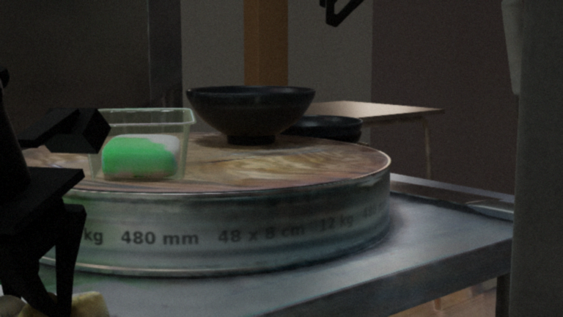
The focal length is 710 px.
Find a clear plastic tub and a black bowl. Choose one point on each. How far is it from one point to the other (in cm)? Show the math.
Clear plastic tub: pixel (160, 133), depth ≈ 69.3 cm
Black bowl: pixel (260, 126), depth ≈ 92.7 cm
Difference across the image ≈ 9.2 cm
Depth difference = 92.7 - 69.3 = 23.4 cm
Straight-line distance = sqrt(difference across the image^2 + depth difference^2) = sqrt(9.2^2 + 23.4^2) = 25.1 cm
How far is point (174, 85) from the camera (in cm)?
122.2
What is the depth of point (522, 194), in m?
0.397
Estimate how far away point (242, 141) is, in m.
0.959
